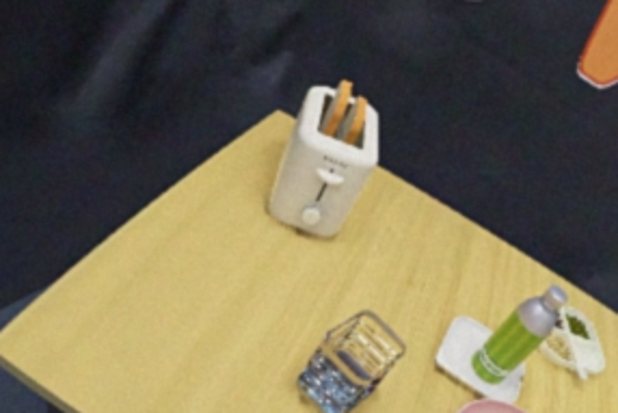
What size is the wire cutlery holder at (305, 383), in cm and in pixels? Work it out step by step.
Actual size ≈ 13.4 cm
Opposite edges: (309, 403), (387, 324)
Size in the image = √((387 − 309)² + (403 − 324)²) = 111 px
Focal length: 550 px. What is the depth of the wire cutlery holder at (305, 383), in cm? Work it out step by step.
Distance = focal length × actual size ÷ size in the image = 550 × 13.4 ÷ 111 = 66.4 cm
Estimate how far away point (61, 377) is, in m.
0.530
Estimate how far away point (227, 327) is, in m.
0.679
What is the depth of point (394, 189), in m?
1.082
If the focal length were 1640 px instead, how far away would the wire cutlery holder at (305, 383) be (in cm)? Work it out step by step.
Distance = focal length × actual size ÷ size in the image = 1640 × 13.4 ÷ 111 = 198.0 cm
